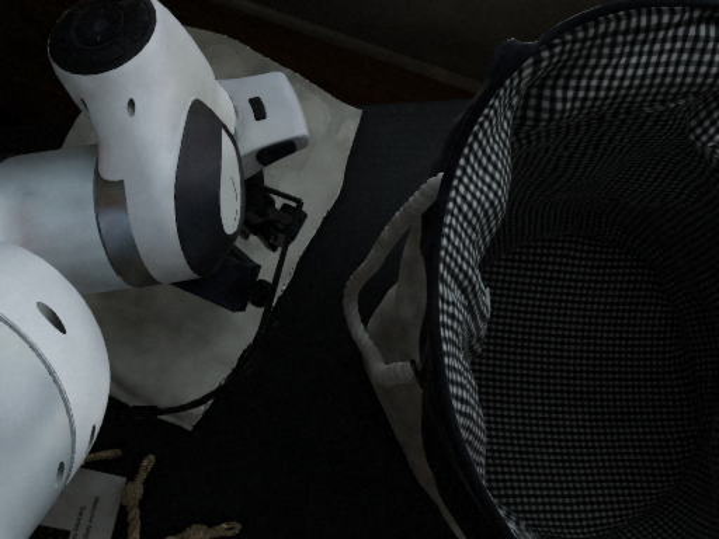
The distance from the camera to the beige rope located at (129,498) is 83.4 cm.
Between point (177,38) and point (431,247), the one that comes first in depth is point (431,247).
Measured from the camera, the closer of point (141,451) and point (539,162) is point (539,162).
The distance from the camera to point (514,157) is 60.9 cm.
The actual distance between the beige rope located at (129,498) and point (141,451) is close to 4.9 cm.
